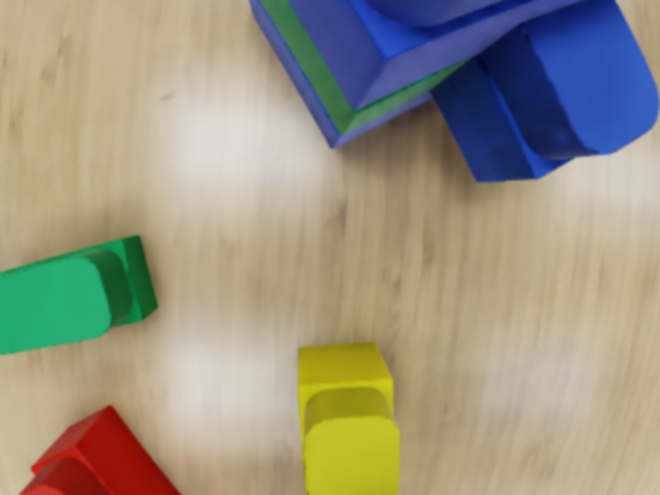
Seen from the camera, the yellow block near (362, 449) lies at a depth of 12.0 centimetres.
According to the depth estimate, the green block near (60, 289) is 12.8 centimetres from the camera.
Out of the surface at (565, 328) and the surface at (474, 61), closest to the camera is the surface at (474, 61).
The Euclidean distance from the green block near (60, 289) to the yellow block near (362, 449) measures 10.9 centimetres.
